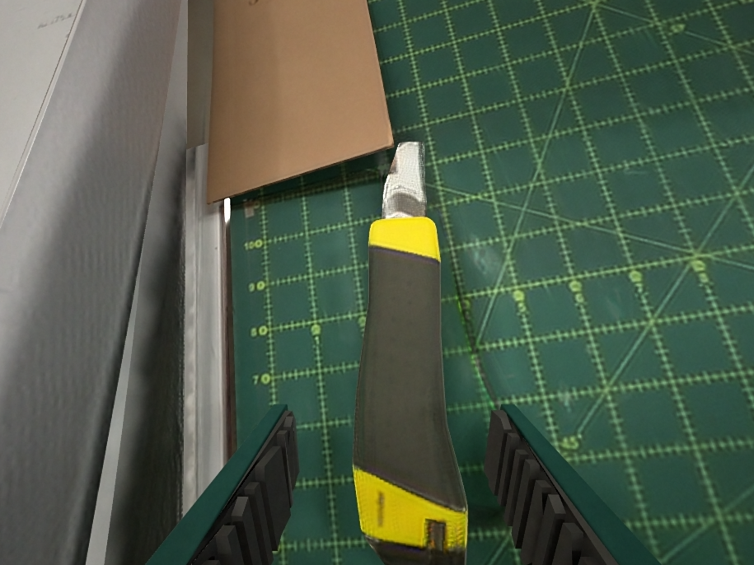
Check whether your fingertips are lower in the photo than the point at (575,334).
yes
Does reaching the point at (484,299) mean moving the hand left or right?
right
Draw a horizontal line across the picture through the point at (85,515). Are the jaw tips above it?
yes
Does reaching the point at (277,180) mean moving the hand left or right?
left
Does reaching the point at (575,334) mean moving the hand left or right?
right
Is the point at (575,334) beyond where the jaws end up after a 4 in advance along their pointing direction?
no
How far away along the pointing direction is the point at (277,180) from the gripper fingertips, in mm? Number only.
84
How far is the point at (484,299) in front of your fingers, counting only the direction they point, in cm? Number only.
5.3
